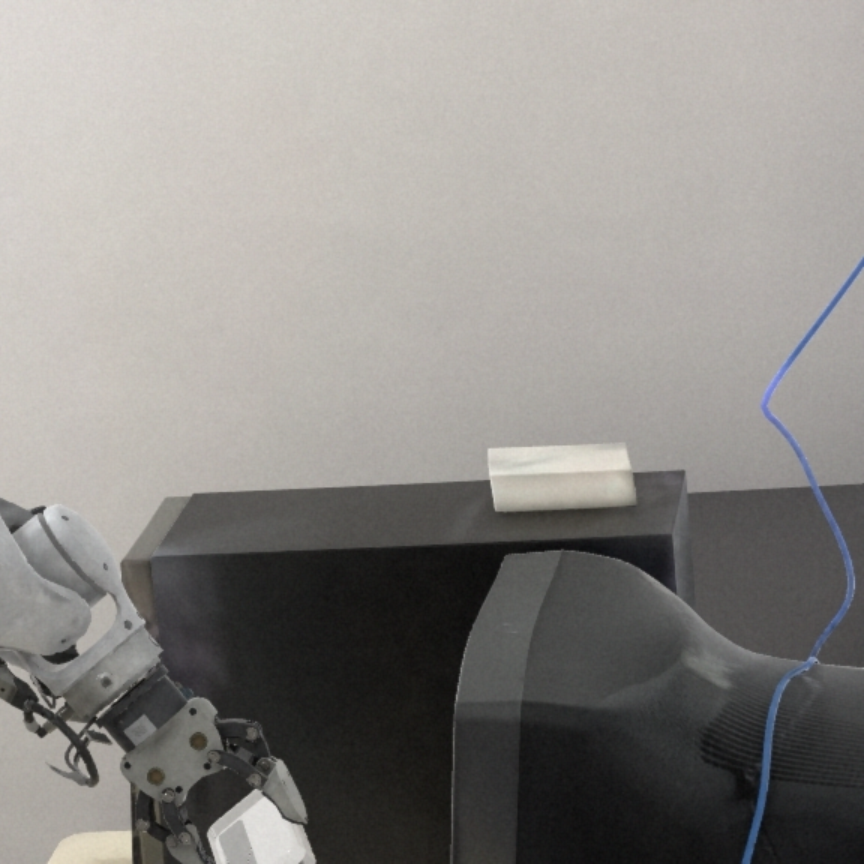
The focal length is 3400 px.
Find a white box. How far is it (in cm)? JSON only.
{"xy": [575, 482], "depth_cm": 284.2}
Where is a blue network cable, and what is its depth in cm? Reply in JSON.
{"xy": [761, 800], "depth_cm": 241.4}
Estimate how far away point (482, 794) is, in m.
2.412
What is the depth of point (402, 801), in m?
2.854
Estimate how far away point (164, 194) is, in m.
4.253
